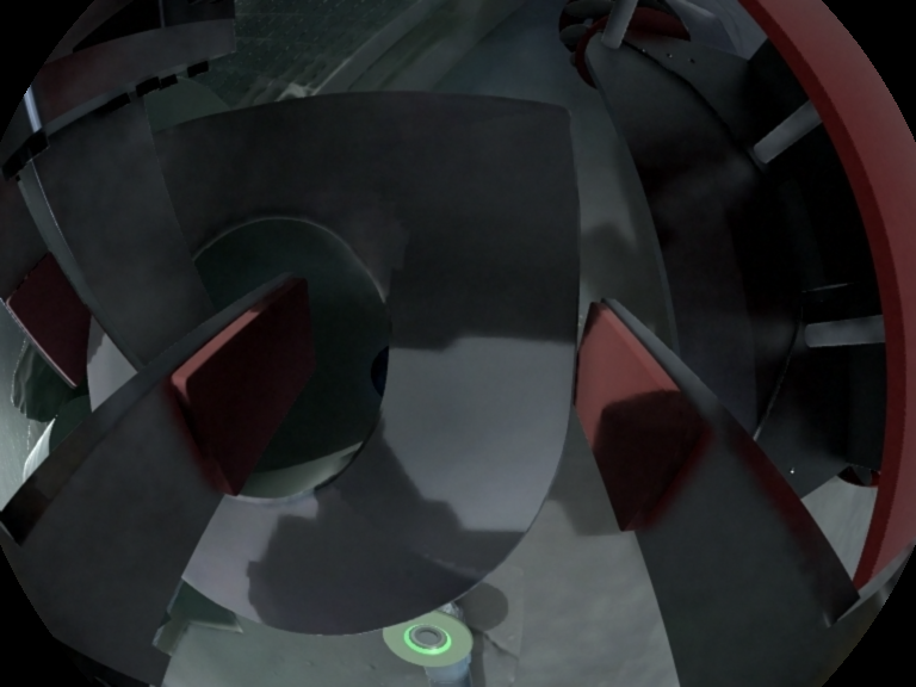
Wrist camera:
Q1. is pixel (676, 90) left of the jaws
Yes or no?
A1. No.

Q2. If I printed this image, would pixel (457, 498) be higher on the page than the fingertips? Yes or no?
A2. No.

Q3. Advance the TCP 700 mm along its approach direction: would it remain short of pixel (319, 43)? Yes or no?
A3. No.

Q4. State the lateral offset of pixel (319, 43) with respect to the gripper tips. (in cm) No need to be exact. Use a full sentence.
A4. With respect to the gripper tips, the lateral displacement of pixel (319, 43) is 17 cm to the left.

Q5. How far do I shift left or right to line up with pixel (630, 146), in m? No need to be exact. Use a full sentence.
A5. Laterally, pixel (630, 146) lies away from the gripper tips by 0.14 m to the right.

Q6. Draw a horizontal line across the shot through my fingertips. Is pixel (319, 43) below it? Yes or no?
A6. No.

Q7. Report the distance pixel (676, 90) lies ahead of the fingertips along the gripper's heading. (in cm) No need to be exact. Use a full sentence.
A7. Moving straight along its axis, the tool tip reaches the level of pixel (676, 90) after 26 cm.

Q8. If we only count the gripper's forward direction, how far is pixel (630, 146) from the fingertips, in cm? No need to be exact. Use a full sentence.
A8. Moving straight along its axis, the tool tip reaches the level of pixel (630, 146) after 22 cm.

